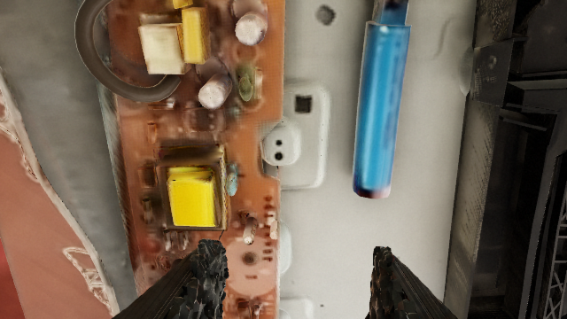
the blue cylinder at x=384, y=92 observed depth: 169 mm.
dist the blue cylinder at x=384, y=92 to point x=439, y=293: 129 mm.
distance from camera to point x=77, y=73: 195 mm.
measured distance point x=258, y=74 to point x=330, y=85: 38 mm.
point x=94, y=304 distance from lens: 251 mm.
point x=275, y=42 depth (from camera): 167 mm.
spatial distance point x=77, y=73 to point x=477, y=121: 179 mm.
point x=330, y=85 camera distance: 190 mm.
